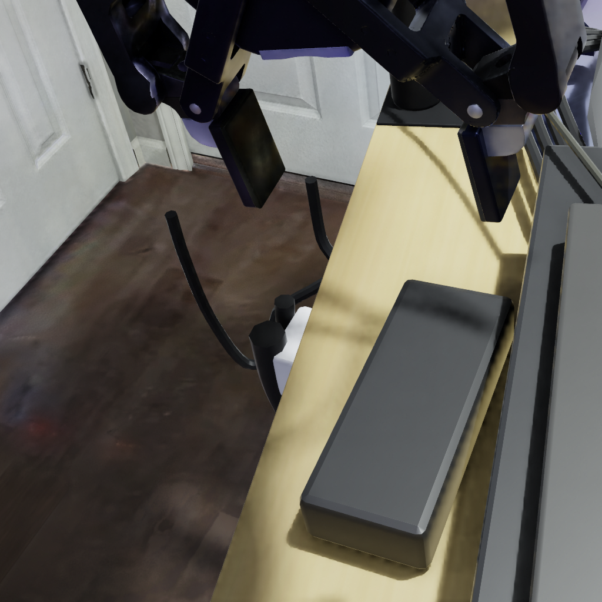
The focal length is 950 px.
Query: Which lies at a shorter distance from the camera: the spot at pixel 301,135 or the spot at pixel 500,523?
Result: The spot at pixel 500,523.
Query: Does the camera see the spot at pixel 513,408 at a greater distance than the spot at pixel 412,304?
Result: No.
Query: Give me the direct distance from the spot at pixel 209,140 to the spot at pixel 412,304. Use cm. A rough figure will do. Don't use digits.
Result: Twenty-four centimetres.
